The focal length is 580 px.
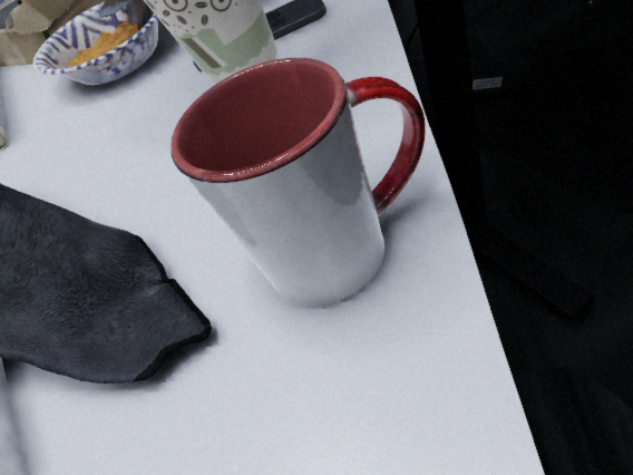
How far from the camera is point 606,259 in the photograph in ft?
3.781

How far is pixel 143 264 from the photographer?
0.371 metres

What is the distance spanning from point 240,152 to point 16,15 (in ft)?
1.558

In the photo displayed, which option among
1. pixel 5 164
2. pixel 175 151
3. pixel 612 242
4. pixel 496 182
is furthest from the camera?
pixel 496 182

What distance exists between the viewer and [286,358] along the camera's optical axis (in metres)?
0.306

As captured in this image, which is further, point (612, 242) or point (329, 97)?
point (612, 242)

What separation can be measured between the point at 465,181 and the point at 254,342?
888mm

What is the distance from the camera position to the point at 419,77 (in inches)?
69.34

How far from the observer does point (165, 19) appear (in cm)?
38.5

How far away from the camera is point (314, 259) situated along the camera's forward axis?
287 millimetres

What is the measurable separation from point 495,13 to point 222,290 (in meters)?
1.798

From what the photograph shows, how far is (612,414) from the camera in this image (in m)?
0.956

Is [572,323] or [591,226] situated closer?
[572,323]

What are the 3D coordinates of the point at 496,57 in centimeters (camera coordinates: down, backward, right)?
(-53.0, -170.8, 53.0)

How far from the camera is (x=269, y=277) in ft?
1.031

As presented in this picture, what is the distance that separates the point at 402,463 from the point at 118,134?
403mm

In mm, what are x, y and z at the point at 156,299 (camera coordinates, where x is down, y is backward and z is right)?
(39, -359, -100)
